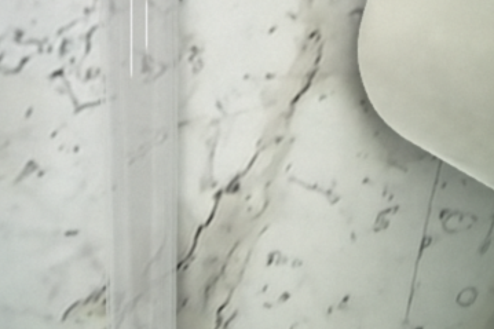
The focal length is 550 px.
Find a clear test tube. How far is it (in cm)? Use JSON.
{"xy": [143, 249], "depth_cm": 10.3}
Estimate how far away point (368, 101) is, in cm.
11.8
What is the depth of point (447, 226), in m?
0.132
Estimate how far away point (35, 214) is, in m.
0.113
